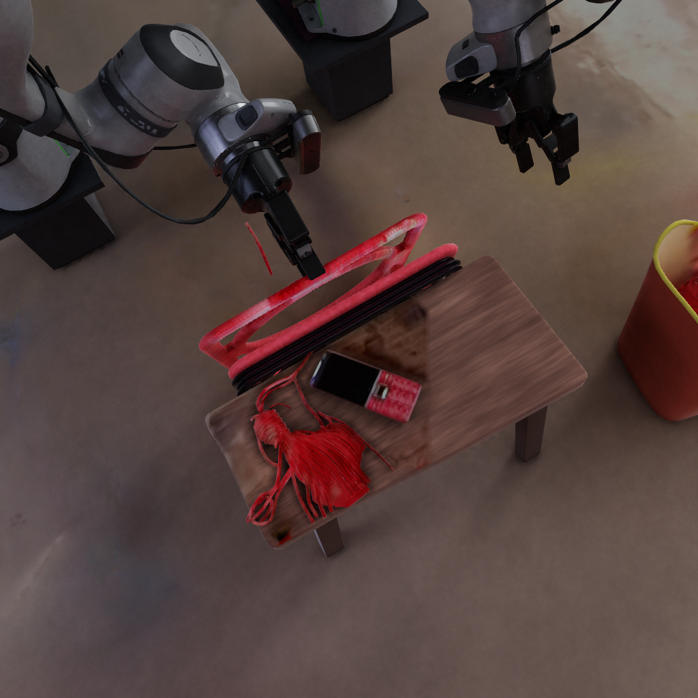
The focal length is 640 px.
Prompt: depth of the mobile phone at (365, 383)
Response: around 731 mm

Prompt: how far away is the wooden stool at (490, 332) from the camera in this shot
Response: around 763 mm

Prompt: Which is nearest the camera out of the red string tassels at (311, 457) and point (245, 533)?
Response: the red string tassels at (311, 457)

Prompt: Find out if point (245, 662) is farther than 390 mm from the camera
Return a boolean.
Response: true

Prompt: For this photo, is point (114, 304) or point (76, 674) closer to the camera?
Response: point (76, 674)

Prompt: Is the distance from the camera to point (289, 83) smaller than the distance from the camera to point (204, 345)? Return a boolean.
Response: false

